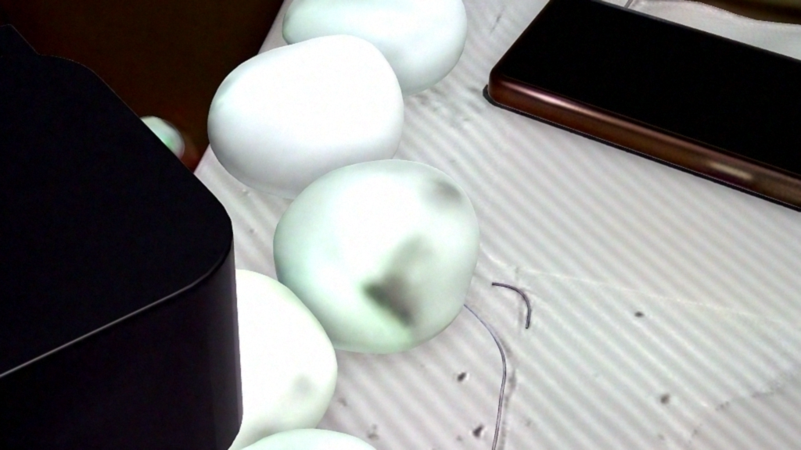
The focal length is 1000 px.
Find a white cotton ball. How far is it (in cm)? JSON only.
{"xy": [330, 244], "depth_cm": 26.3}
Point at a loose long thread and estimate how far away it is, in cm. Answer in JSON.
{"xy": [494, 439], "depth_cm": 26.5}
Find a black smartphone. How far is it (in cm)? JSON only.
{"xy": [613, 49], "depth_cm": 38.6}
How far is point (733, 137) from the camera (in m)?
0.349
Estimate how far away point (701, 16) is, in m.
0.428
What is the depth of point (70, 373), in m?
0.093
